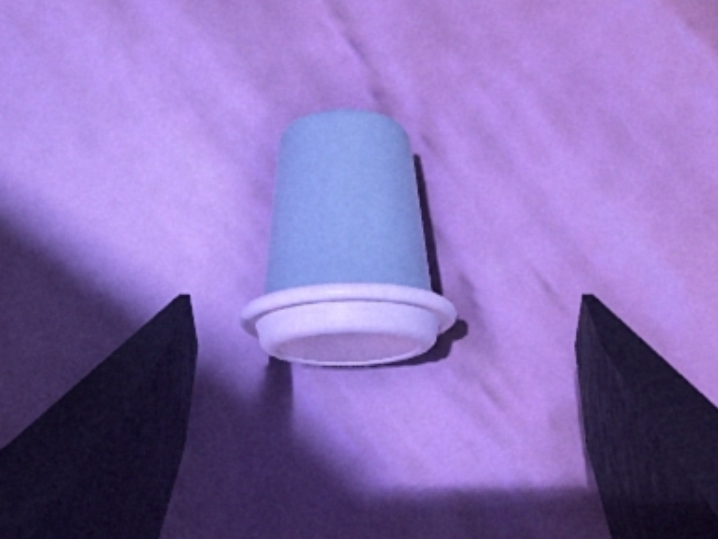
Operator: please estimate depth for pixel (109, 332)
A rough figure will do. Tell me briefly.
Robot: Roughly 7 inches.
Operator: please estimate depth for the small container seen at (360, 198)
A rough figure will do. Tell me briefly.
Robot: Roughly 6 inches.
Operator: please estimate depth for pixel (463, 392)
A rough figure will do. Tell me briefly.
Robot: Roughly 7 inches.
